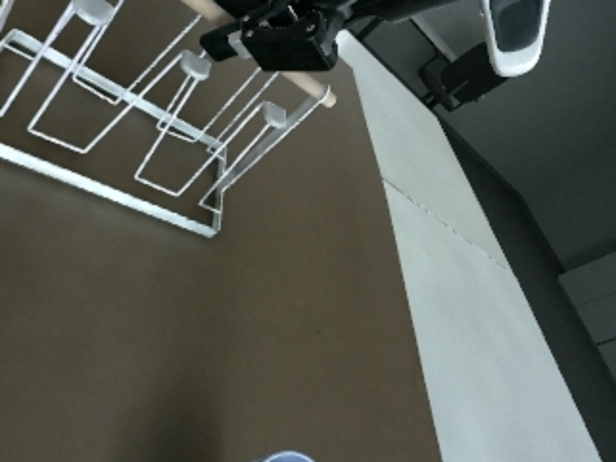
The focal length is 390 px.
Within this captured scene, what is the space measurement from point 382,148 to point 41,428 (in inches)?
31.54

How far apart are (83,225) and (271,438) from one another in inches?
9.14

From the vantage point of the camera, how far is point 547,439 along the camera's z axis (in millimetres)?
731

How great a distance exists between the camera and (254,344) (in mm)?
383

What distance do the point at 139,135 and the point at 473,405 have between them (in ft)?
1.913

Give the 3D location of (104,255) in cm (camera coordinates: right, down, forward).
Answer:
(-16.1, 1.6, 31.8)

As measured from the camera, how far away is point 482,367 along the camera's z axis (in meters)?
0.693

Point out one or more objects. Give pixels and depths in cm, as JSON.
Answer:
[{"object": "white wire cup holder", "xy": [194, 64], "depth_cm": 24.8}]

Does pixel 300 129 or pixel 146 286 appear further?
pixel 300 129

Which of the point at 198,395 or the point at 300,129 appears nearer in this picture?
the point at 198,395

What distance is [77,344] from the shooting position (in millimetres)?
280

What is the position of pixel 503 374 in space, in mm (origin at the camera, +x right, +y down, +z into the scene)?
(351, 248, 737)

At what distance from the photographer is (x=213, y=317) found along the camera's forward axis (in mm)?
365

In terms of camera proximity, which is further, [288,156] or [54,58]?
[288,156]

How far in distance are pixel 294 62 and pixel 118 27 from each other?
13.73 inches

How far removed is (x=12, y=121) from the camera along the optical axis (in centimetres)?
31.2

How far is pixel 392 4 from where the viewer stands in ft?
0.686

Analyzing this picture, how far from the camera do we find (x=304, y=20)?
0.683ft
